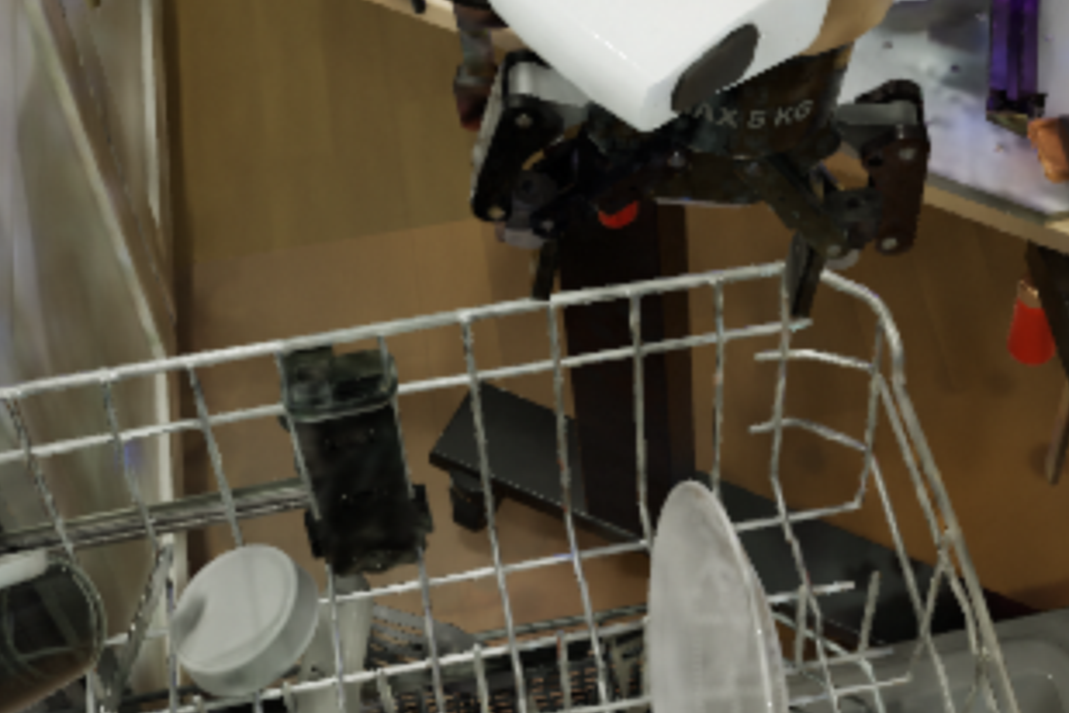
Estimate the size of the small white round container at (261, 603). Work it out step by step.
Real size ≈ 7.4 cm
Opposite edges: (188, 674), (298, 564)
Size in pixels = sqrt((298 - 188)^2 + (674 - 564)^2) = 156 px
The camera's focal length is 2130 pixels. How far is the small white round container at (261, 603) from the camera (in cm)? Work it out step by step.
Depth = focal length * real size / size in pixels = 2130 * 7.4 / 156 = 101.0 cm
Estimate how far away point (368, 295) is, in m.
1.935
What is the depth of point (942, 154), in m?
1.104
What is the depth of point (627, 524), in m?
1.676
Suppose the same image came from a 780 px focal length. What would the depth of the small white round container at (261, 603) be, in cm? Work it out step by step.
Depth = focal length * real size / size in pixels = 780 * 7.4 / 156 = 37.0 cm
